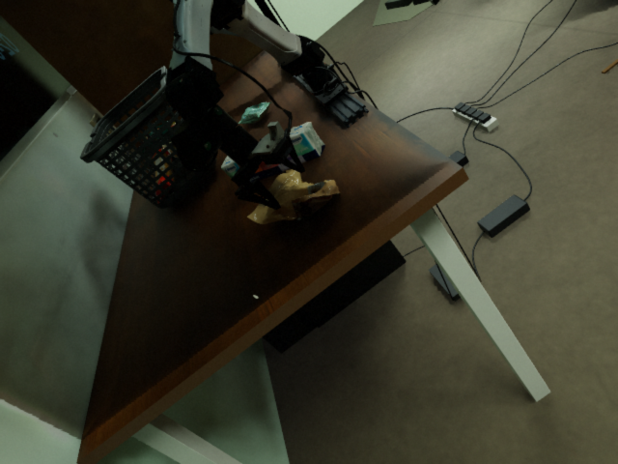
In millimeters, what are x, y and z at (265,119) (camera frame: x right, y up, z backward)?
(-136, 349, -1478)

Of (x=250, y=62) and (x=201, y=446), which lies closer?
(x=201, y=446)

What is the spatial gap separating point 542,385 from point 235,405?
0.847 metres

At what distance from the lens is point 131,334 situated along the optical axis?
1026mm

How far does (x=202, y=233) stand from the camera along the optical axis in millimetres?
1170

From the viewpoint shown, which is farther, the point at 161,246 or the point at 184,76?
the point at 161,246

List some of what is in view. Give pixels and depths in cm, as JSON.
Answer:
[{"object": "dark grey plastic basket", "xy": [151, 107], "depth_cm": 121.6}, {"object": "beige crumpled bag", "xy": [300, 198], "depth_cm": 86.7}]

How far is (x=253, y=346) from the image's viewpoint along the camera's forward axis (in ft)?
6.092

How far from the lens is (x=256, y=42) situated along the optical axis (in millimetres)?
1047

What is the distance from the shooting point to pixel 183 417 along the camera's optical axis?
3.852 ft

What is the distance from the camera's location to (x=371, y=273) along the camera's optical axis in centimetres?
176.3

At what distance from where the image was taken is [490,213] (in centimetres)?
164.6

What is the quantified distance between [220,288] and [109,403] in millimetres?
293

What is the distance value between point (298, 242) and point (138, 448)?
0.544 meters

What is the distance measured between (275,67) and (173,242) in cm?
91.0

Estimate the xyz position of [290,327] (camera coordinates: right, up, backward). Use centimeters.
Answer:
(-7.1, -35.9, -179.8)

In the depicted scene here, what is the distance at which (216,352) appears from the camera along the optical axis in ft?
2.619

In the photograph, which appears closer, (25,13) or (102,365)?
(102,365)
